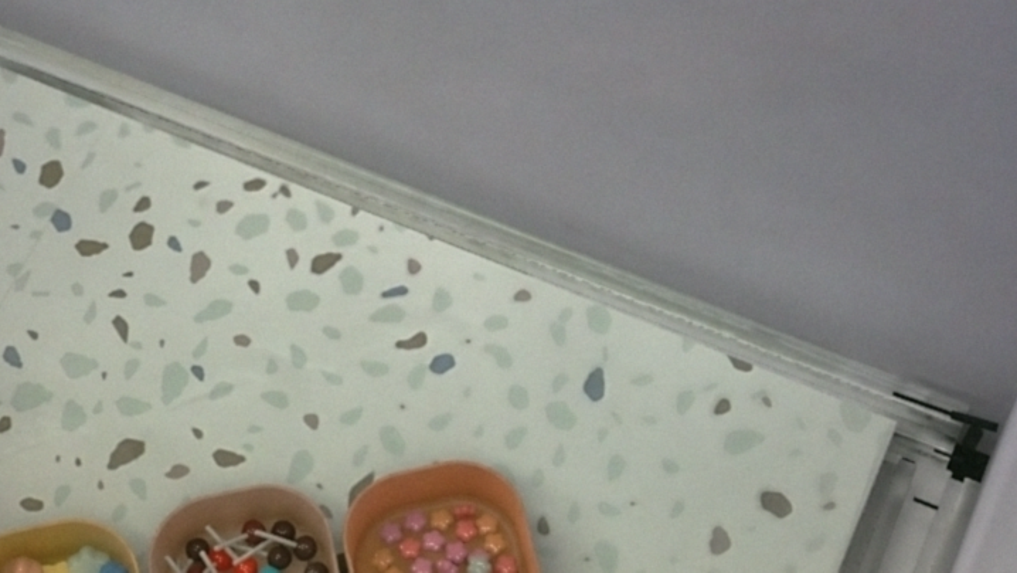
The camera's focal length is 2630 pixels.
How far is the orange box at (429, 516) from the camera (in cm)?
143.9
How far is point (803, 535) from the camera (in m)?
1.47
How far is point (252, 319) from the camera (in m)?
1.54
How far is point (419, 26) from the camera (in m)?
1.43
